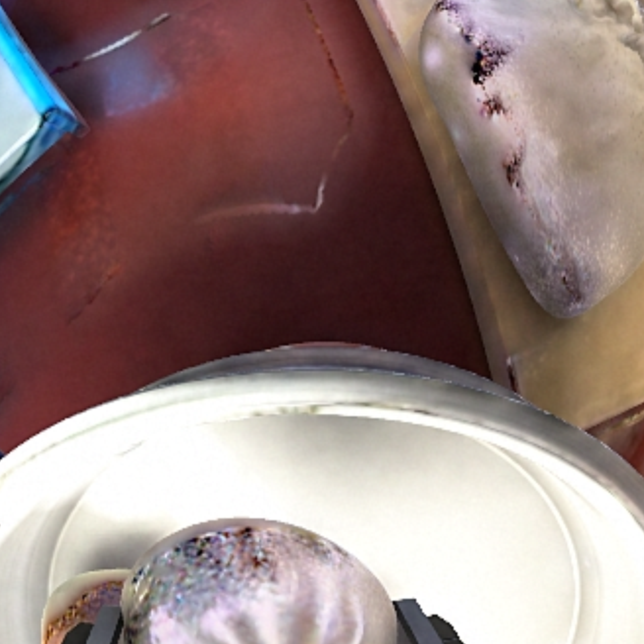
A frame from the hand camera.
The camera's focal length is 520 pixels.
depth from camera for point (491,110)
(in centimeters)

21.6

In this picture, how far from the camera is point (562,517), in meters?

0.175

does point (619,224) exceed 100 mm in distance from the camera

Yes.

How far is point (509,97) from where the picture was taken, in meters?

0.210

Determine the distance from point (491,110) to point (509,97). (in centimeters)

1.1

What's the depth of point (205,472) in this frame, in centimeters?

17.6

